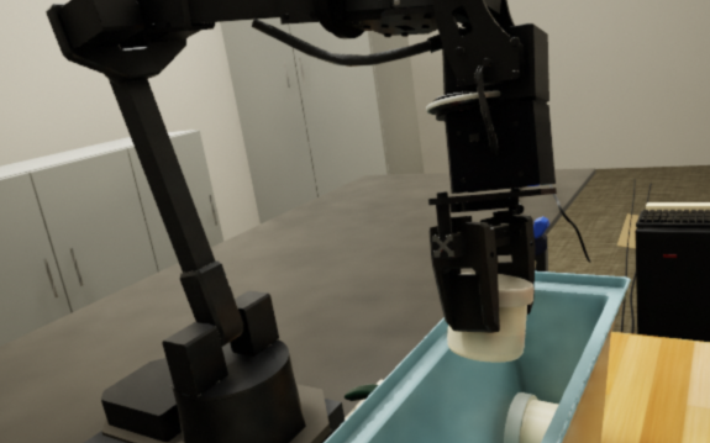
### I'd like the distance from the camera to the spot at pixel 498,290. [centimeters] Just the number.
28.8

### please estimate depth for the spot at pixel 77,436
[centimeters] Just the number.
66.5

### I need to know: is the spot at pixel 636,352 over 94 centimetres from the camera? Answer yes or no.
No.

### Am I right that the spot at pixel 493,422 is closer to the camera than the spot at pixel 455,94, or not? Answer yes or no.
No.

